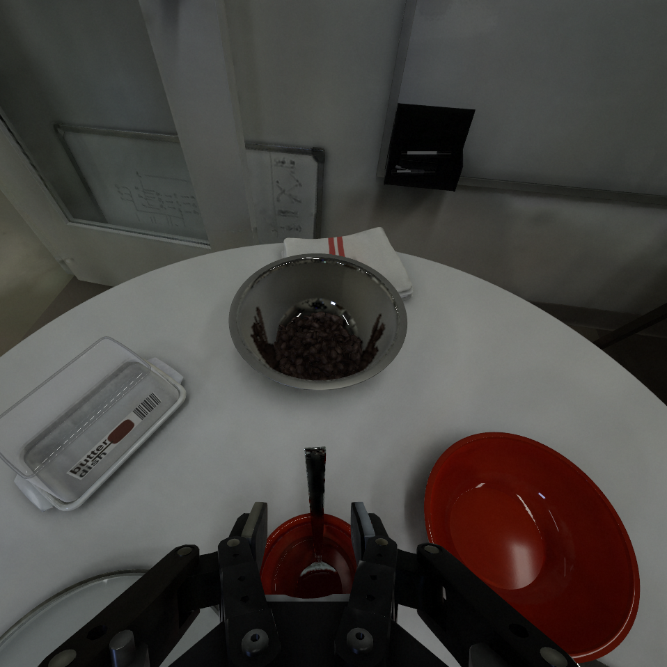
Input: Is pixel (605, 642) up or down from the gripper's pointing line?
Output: It's down in the gripper's frame.
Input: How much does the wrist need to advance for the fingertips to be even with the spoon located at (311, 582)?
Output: Roughly 93 millimeters.
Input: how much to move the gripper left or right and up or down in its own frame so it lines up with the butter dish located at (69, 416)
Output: It's 215 millimeters left and 34 millimeters up.
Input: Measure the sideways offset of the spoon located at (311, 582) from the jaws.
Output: Something like 2 millimeters right.
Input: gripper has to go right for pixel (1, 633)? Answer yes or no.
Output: no
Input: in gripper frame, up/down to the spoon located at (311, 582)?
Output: Should be 101 millimeters down.
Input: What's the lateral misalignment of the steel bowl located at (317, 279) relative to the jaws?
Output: About 10 millimeters right.
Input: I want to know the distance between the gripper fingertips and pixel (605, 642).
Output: Looks like 240 millimeters.
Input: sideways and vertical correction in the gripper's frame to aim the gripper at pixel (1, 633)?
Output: It's 257 millimeters left and 143 millimeters down in the gripper's frame.
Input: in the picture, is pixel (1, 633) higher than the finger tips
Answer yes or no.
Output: No.
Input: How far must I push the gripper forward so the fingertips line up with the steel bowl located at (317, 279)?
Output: The steel bowl located at (317, 279): 258 millimeters.
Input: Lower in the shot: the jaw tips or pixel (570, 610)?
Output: In the shot, pixel (570, 610) appears lower than the jaw tips.
